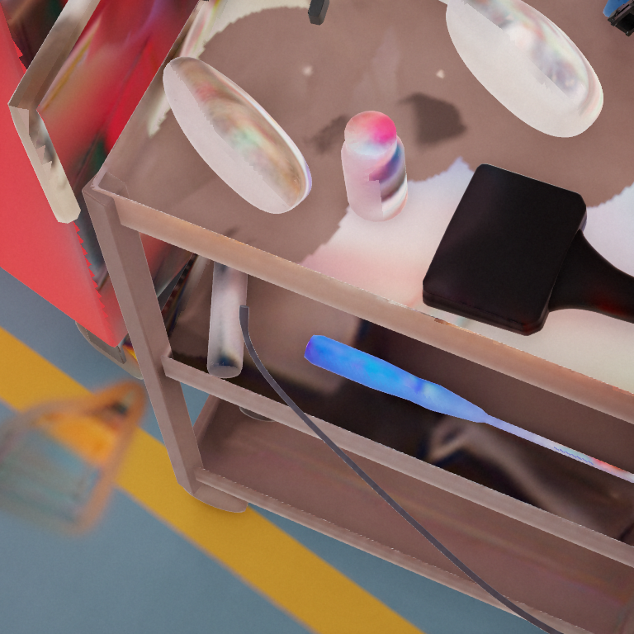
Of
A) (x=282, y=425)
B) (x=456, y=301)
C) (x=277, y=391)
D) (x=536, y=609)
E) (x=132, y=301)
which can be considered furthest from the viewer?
(x=282, y=425)

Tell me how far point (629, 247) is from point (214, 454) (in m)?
0.725

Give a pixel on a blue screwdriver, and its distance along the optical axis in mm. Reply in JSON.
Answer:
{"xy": [345, 363], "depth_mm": 1457}

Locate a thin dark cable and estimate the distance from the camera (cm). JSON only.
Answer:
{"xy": [244, 313], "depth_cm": 105.0}

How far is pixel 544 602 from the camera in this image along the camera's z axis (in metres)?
1.688

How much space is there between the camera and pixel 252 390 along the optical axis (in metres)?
1.480

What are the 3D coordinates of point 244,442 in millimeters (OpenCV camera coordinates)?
(-86, 149, 1783)

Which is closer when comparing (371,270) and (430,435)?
(371,270)

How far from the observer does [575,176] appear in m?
1.224

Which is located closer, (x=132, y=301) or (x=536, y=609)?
(x=132, y=301)

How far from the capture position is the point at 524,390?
1.472 m

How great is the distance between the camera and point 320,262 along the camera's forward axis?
1195 mm

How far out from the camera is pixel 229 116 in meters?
1.127

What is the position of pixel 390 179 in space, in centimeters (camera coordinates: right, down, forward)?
(5.6, -10.6, 115.4)

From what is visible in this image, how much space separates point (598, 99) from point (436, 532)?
70.9cm

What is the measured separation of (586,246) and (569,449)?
33.4cm

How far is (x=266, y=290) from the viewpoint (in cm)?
152.8

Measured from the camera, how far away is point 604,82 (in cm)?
126.3

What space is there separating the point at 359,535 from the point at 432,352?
29.2 centimetres
